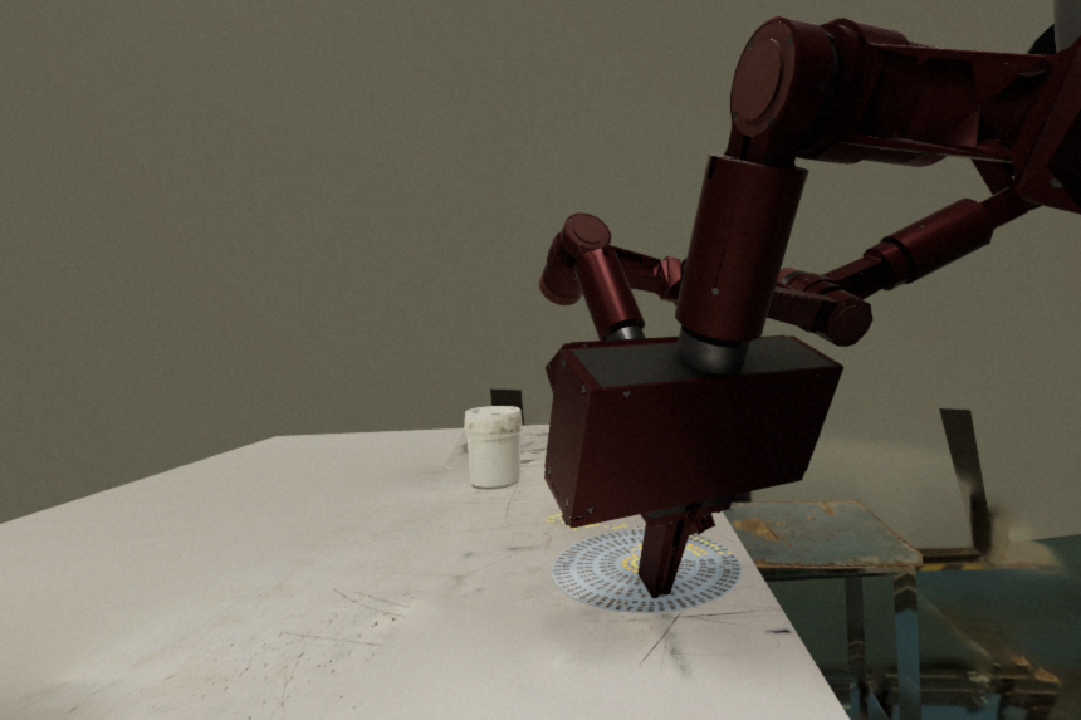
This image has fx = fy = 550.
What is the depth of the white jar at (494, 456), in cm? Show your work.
Physical size ≈ 6.6 cm
Opposite edges: (493, 432), (496, 488)
Size in the image = √((496 - 493)² + (488 - 432)²) = 56 px
Depth = focal length · physical size / size in the image = 550 · 6.6 / 56 = 64.8 cm
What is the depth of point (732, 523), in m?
1.09
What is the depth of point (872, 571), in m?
0.92
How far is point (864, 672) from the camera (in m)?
1.18
